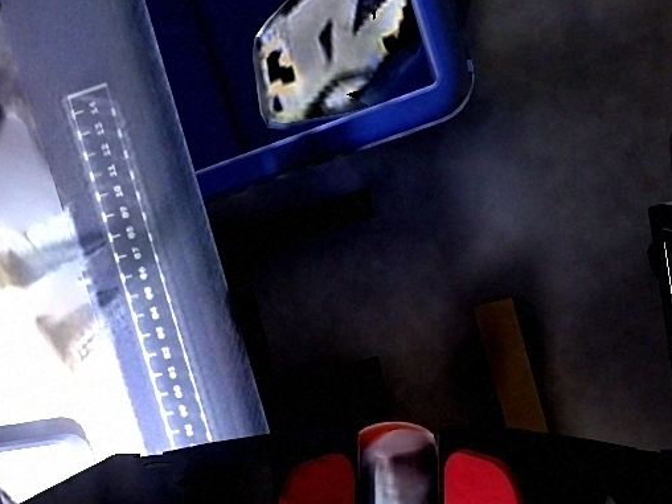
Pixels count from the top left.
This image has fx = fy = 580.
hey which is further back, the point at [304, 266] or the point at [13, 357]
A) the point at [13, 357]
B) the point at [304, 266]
B)
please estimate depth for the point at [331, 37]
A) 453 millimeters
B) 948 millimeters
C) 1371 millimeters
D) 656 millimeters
D)
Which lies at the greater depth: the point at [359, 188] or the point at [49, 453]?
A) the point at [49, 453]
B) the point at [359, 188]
B)
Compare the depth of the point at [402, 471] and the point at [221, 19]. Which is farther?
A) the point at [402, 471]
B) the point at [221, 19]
B)
